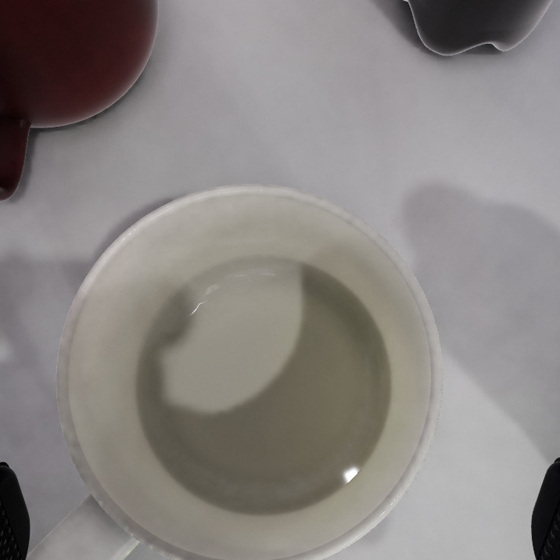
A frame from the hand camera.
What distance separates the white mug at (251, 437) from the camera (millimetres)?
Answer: 189 millimetres
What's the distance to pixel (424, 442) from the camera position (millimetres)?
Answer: 118 millimetres
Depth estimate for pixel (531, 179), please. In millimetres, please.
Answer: 225 millimetres
